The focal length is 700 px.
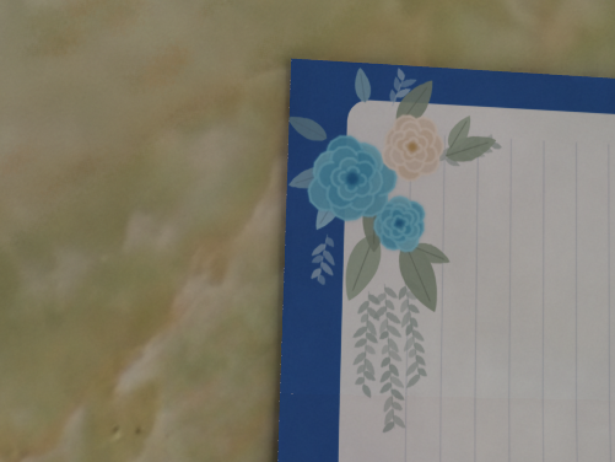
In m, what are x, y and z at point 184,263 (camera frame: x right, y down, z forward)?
(-0.031, 0.008, 0.176)

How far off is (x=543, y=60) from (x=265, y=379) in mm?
112

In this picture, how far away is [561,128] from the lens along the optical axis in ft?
0.616

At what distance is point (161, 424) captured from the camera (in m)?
0.172

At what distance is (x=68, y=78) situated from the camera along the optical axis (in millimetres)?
176

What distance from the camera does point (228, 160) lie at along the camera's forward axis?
17.9cm

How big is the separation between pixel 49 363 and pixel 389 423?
85mm

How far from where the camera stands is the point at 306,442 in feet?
0.568

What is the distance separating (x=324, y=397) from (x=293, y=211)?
0.154 ft

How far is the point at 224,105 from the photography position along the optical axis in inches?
7.09

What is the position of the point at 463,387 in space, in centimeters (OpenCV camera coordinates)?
(3.9, 4.0, 17.9)

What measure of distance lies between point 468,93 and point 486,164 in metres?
0.019

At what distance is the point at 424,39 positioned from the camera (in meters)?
0.187

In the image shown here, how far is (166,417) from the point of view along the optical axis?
6.77 inches

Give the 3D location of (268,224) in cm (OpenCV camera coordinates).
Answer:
(-1.0, -0.2, 17.9)

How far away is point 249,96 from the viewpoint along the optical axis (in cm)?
18.1

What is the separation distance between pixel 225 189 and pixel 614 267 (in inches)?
4.07
